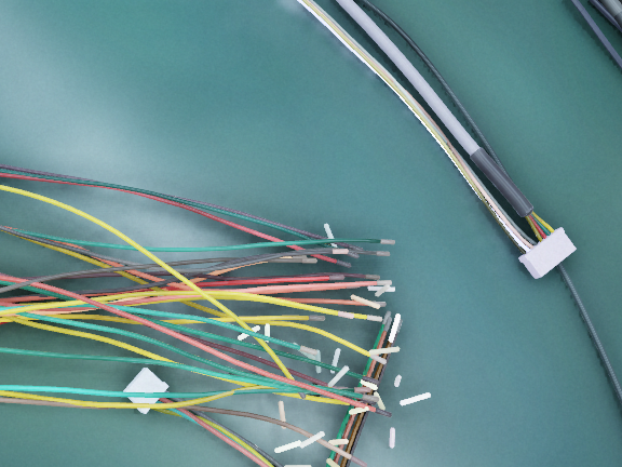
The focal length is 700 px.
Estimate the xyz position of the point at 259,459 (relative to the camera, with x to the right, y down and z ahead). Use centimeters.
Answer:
(-1.6, 7.2, 22.3)

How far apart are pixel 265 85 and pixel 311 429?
13.2 cm

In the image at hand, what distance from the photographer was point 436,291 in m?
0.268

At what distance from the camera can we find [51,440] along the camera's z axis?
212 millimetres

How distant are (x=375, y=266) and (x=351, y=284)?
0.019m

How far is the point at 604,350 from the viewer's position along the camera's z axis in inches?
10.86

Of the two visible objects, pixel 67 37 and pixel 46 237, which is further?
pixel 67 37

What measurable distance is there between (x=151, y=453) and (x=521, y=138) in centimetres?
19.7

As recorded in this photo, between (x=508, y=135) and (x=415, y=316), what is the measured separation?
0.095 m

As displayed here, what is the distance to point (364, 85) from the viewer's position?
0.958 feet

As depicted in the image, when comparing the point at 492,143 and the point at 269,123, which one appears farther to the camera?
the point at 492,143

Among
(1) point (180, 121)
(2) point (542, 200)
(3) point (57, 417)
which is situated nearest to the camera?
(3) point (57, 417)

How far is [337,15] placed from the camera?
11.85 inches

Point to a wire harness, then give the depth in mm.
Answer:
(556, 241), 281 mm

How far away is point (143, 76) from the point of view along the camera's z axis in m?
0.265

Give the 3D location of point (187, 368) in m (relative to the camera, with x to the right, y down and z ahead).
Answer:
(-0.038, 0.041, 0.216)

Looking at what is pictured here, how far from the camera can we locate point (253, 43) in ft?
0.932

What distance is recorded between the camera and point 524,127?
30.8 cm
